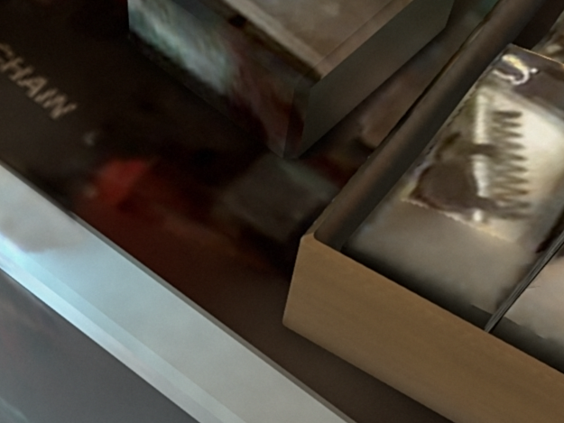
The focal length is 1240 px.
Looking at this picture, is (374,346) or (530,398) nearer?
(530,398)

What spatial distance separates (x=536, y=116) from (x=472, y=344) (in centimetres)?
9.3

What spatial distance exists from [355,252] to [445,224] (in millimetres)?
31

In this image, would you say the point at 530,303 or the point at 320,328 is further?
the point at 320,328

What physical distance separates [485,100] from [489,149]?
0.066ft

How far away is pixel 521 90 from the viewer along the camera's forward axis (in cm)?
44.6

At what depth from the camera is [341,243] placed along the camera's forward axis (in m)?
0.46

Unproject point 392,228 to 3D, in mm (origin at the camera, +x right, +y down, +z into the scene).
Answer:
(37, 6, 419)

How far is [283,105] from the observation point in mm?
456

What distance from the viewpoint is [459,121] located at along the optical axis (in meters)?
0.44

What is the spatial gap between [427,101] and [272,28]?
2.44 inches

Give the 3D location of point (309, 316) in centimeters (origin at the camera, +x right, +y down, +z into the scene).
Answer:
(0.9, 3.7, 44.5)

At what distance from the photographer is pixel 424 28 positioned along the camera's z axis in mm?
499

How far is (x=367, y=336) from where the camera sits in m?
0.43

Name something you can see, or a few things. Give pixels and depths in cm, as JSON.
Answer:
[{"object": "silver pack", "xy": [522, 105], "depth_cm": 44.3}]

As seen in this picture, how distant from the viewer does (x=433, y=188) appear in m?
0.43

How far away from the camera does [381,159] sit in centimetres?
42.2

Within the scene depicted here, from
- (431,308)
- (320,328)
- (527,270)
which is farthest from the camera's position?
(320,328)
